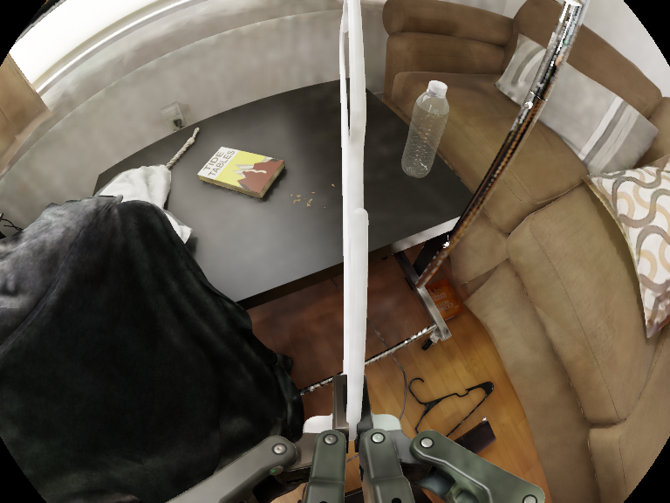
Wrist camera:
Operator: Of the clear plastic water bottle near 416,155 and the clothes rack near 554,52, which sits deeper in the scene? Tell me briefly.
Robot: The clear plastic water bottle is the more distant one.
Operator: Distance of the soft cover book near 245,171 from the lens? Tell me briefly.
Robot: The soft cover book near 245,171 sits about 19.1 inches away.
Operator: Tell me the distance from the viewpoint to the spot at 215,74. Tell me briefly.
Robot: Estimated at 31.3 inches.
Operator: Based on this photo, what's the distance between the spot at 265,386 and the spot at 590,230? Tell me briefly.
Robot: 34.3 inches or so.
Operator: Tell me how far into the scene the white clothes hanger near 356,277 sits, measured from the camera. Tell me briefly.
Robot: I'd estimate 3.5 inches.
